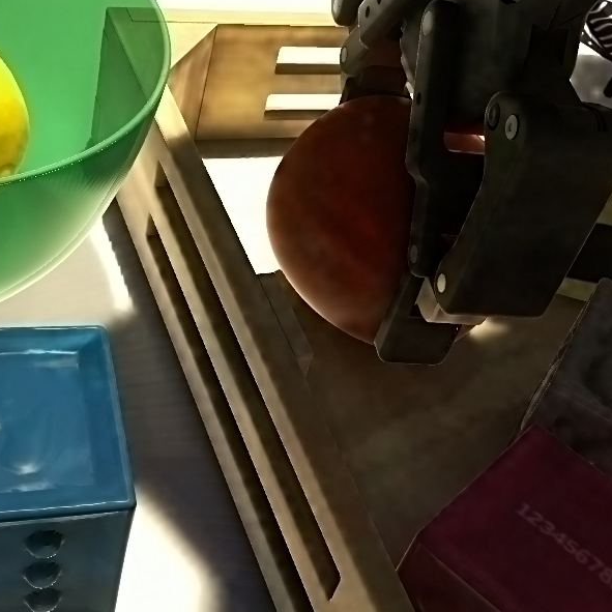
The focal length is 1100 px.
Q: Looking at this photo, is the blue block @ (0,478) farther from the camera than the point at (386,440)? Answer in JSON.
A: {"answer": false}
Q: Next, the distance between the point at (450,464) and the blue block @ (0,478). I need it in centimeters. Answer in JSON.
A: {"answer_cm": 14.5}
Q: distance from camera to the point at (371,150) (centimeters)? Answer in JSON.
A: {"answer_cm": 31.0}
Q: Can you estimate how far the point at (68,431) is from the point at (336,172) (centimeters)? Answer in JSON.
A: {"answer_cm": 11.1}
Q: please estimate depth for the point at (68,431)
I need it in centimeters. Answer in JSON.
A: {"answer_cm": 24.5}
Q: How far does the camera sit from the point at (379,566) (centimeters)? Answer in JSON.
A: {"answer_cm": 23.6}
